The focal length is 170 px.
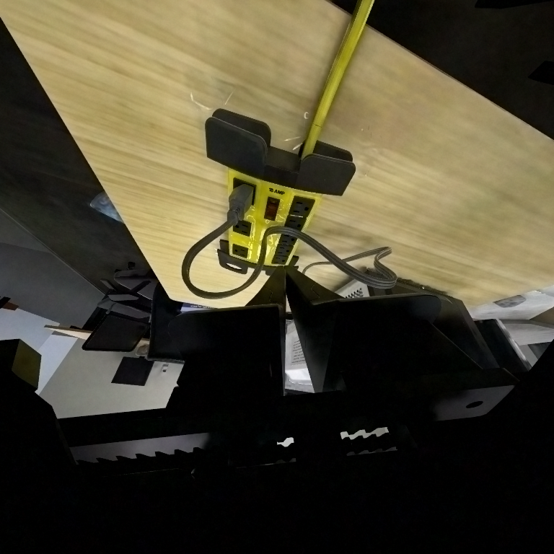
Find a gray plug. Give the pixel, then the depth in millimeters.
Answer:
(243, 200), 179 millimeters

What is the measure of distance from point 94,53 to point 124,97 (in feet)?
0.090

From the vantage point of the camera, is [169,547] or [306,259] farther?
[306,259]

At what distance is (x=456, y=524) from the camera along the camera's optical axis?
0.012m

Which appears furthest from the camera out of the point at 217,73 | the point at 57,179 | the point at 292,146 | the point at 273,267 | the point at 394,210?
the point at 57,179

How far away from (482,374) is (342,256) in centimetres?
33.8

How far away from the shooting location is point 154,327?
1.111m

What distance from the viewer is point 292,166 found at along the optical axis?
0.181 meters

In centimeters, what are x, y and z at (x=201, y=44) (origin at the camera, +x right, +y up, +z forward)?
(-6.3, 19.5, 13.9)

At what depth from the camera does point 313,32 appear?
5.13 inches

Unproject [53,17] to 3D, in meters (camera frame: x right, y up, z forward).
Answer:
(-0.180, 0.209, 0.134)

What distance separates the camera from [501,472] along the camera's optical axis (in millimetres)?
11

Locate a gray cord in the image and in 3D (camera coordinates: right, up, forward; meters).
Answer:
(304, 237), at (0.036, 0.053, 0.224)

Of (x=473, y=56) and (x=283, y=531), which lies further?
(x=473, y=56)

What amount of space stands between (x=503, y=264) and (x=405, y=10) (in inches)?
34.07

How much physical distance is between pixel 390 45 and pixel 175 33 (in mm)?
174

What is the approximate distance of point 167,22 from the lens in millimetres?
132

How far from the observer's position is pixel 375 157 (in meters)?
0.197

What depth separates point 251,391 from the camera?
0.142ft
